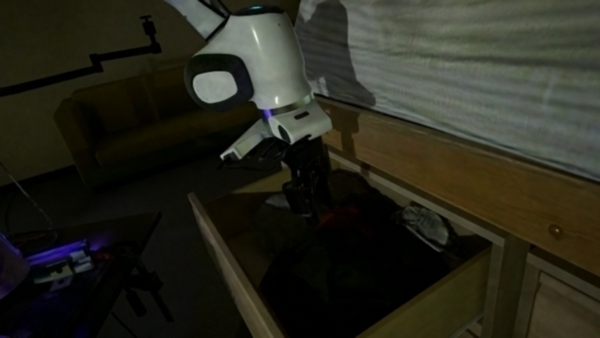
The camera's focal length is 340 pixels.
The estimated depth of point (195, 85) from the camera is 48.8 cm.
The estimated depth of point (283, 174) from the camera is 104.1 cm.
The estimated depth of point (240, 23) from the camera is 44.1 cm.
